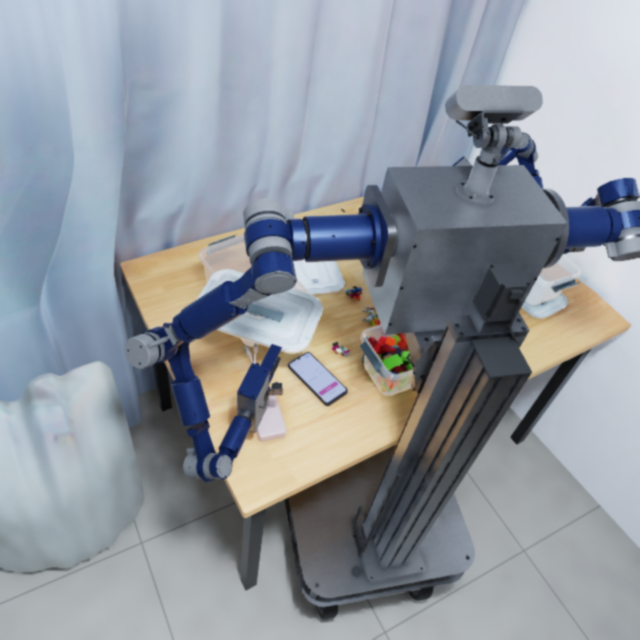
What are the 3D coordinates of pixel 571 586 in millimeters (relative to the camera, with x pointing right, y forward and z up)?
(876, 2018, -929)

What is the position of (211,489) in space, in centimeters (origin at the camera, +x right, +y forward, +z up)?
(-39.3, 209.6, -61.4)

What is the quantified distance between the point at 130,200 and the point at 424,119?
1038 mm

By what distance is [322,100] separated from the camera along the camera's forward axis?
1.751 meters

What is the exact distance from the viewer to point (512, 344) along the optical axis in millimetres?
1008

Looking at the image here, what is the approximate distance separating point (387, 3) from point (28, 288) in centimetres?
122.0

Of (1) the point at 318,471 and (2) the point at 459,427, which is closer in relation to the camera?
(2) the point at 459,427

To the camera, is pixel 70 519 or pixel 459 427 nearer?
pixel 459 427

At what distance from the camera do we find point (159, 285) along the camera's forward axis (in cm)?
172.6

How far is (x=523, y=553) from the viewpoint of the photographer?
207.7cm

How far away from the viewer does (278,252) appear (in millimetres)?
965

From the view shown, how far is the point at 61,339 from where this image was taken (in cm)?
173.6

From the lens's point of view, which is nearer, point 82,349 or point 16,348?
point 16,348

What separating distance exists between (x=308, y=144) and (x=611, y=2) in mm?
929

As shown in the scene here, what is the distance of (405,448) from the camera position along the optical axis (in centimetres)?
127.3

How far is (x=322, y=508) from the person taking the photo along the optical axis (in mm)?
1727

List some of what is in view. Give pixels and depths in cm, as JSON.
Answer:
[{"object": "phone", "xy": [327, 387], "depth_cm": 153.7}, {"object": "lid", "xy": [548, 309], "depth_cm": 185.8}]

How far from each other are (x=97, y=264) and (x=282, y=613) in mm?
1222
